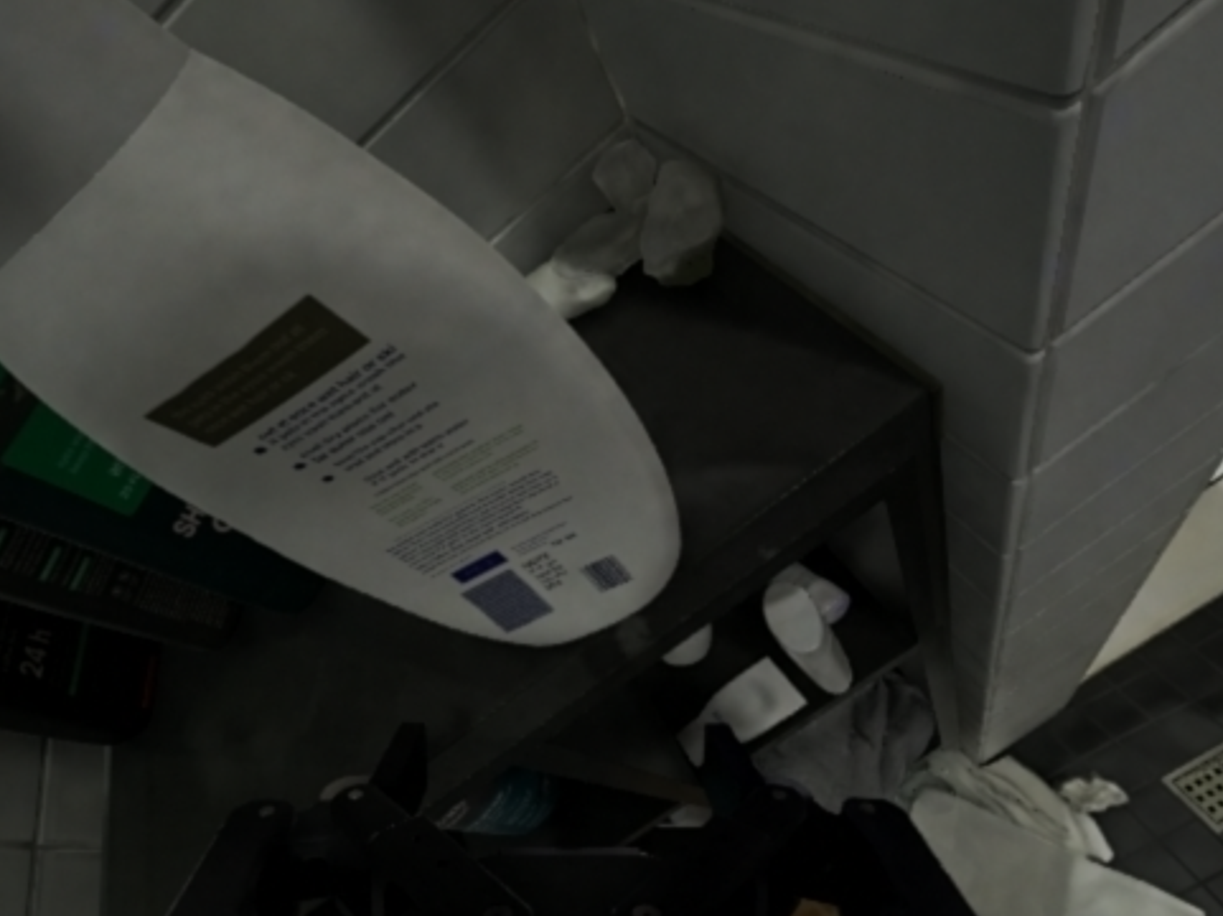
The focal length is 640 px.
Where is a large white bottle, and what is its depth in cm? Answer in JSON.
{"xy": [222, 306], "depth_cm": 11.2}
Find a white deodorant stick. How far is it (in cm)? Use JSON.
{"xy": [784, 624], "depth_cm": 38.1}
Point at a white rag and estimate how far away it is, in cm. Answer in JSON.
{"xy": [1018, 805], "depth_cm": 83.5}
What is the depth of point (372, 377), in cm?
13.8
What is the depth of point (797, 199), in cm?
22.9
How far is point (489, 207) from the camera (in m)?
0.326
